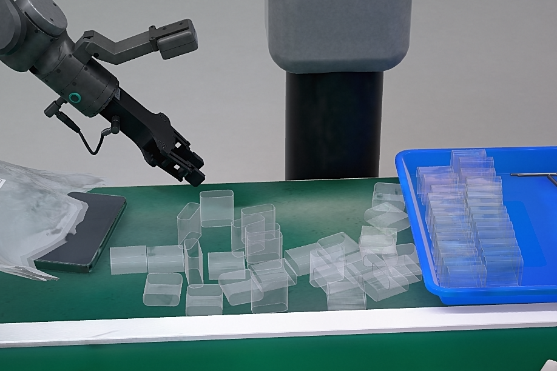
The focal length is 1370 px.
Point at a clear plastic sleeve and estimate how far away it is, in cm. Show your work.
Pixel: (276, 287)
Endpoints: (251, 293), (288, 293)
Apparent span = 288 - 251 = 37 px
Real span: about 4.2 cm
Distance = focal length * real span / apparent span = 1370 * 4.2 / 37 = 155.5 cm
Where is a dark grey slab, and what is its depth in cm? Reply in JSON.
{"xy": [102, 205], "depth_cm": 172.2}
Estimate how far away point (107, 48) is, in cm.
152.6
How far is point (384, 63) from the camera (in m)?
1.730
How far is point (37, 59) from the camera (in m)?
1.525
